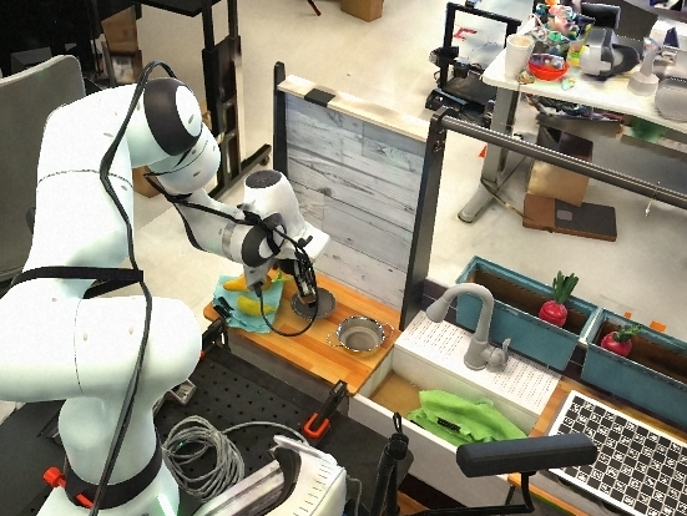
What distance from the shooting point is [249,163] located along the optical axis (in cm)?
287.2

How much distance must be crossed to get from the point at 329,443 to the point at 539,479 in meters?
0.39

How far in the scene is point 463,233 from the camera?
2716 mm

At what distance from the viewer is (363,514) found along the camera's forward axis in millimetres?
1084

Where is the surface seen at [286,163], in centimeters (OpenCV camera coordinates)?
(-12.2, -19.9, 154.3)

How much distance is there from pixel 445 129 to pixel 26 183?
96.2 cm

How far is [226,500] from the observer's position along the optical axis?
105.6 centimetres

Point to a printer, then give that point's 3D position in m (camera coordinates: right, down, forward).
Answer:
[469,99], at (0.566, -0.715, 3.285)

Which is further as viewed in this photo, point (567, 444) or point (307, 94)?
point (307, 94)

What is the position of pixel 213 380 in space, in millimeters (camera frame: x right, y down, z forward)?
(-225, 213, 1266)

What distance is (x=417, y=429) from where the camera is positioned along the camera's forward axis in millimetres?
1397

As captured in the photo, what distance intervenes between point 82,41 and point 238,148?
2.478 ft

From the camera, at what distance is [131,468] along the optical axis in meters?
0.91

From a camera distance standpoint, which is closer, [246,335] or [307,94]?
[307,94]

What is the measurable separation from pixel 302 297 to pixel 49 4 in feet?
5.94

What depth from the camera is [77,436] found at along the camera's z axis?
857mm

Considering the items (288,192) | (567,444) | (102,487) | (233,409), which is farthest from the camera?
(288,192)

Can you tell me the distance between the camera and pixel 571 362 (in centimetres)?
145.6

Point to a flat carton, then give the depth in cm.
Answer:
[594,218], 276.6 cm
